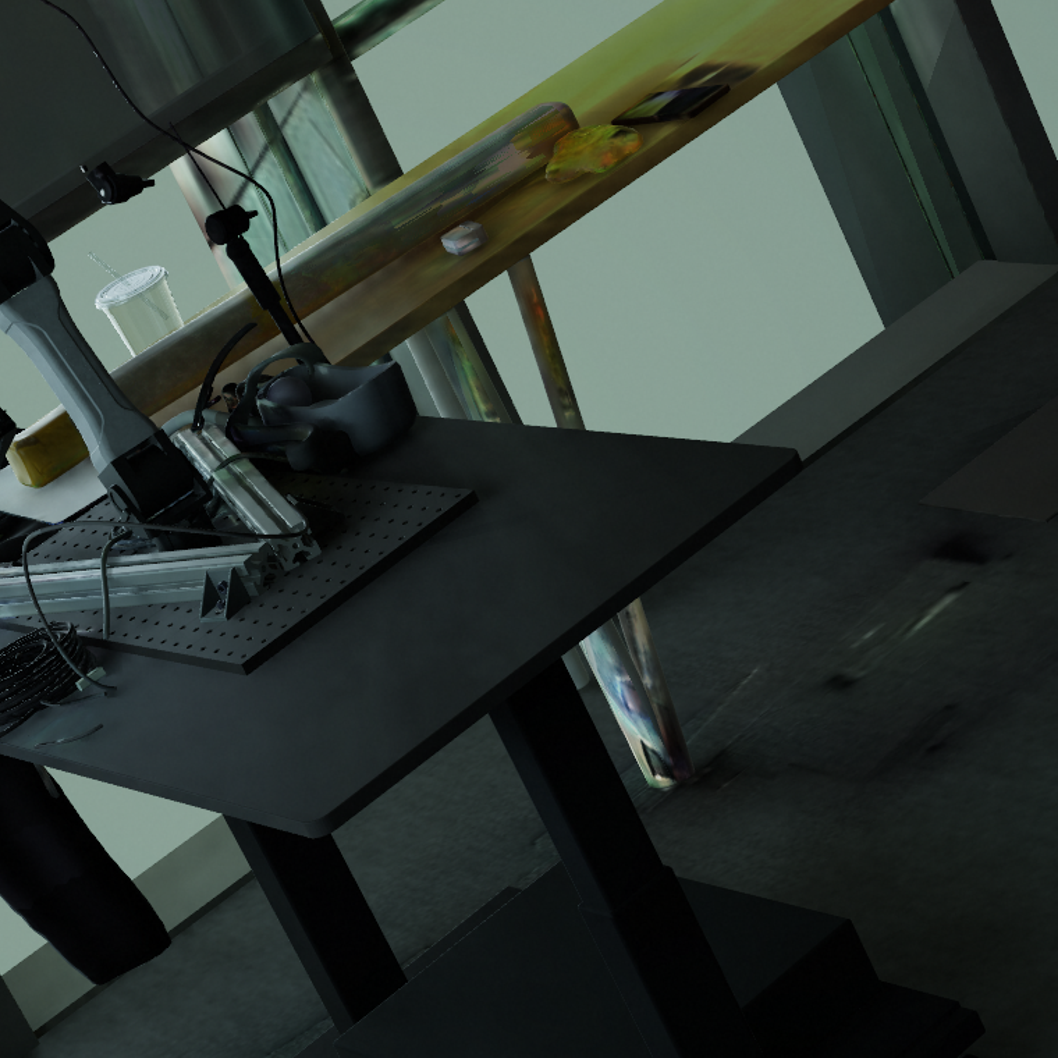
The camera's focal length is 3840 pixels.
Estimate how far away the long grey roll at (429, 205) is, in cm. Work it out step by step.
Physical size ≈ 6.8 cm
Edge pixels: (414, 182), (444, 228)
Size in the image = sqrt((444 - 414)^2 + (228 - 182)^2) = 55 px
Depth = focal length * physical size / size in the image = 3840 * 6.8 / 55 = 474.8 cm
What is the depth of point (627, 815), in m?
3.508
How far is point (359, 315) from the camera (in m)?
4.517
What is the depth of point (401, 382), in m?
3.936
